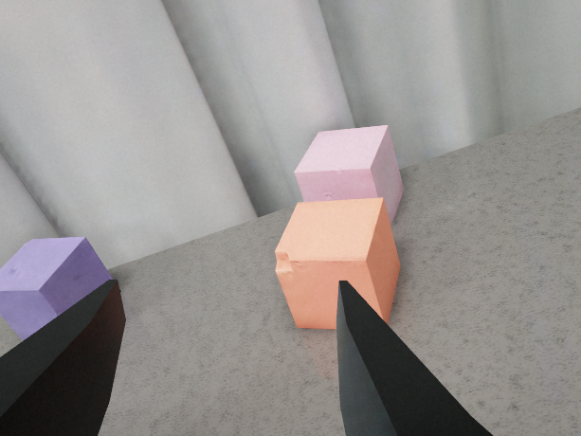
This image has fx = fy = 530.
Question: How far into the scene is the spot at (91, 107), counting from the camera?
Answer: 40.8 centimeters.

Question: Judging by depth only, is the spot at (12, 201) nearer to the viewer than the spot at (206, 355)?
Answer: No.

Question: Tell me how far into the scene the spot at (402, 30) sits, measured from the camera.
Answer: 43.3 centimeters.

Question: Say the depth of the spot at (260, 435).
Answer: 29.9 centimeters.

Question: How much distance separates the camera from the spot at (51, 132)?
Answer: 42.0 centimeters.

